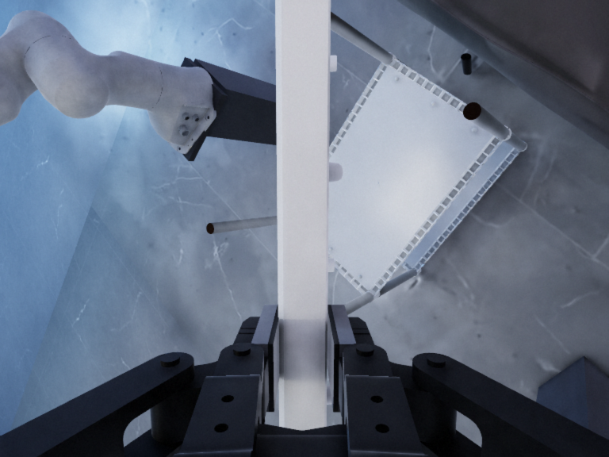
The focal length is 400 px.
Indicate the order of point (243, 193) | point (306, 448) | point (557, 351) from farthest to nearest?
point (243, 193) → point (557, 351) → point (306, 448)

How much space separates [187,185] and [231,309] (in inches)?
21.91

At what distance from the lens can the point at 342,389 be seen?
0.365ft

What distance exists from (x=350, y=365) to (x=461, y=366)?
0.029 m

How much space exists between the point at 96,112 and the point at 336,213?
528 mm

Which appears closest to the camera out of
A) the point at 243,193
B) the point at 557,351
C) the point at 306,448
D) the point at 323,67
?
the point at 306,448

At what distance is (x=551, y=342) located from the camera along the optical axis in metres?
1.012

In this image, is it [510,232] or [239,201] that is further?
[239,201]

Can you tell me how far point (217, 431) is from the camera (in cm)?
7.3

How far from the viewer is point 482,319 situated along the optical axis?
1.099 meters

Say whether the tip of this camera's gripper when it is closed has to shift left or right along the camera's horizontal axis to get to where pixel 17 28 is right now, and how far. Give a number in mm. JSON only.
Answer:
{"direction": "left", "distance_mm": 514}

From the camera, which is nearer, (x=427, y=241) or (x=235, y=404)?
(x=235, y=404)

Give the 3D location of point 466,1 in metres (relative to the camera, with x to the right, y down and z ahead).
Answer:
(0.300, -0.421, 0.742)

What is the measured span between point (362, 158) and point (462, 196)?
34.4cm

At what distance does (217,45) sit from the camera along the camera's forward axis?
1.544 metres

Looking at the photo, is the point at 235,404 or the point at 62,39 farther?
the point at 62,39

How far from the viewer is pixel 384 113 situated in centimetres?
84.1

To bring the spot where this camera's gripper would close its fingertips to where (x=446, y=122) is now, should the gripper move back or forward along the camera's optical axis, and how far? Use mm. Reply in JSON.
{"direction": "forward", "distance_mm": 625}

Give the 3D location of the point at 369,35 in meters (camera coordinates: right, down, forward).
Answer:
(0.194, -0.580, 1.203)

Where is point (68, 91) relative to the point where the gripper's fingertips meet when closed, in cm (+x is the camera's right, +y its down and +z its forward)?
(-40.3, -27.4, 53.5)

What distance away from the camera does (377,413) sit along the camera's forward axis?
76mm

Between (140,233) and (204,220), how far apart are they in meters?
0.457

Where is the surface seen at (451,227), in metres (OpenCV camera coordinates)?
(0.400, -0.003, 1.090)

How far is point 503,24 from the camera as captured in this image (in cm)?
71.2

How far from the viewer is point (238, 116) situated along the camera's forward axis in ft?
3.575

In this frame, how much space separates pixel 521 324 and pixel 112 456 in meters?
1.155

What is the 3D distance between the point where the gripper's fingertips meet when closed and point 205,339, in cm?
170.5
